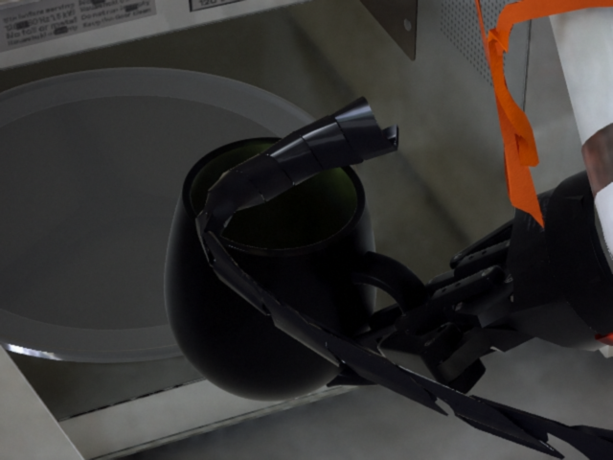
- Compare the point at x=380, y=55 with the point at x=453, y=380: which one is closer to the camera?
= point at x=453, y=380
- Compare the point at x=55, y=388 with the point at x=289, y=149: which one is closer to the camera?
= point at x=289, y=149
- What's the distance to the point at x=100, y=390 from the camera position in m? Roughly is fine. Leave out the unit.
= 1.07
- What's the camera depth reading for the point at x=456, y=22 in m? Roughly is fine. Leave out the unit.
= 1.11
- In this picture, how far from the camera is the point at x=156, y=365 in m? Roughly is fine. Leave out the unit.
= 1.09
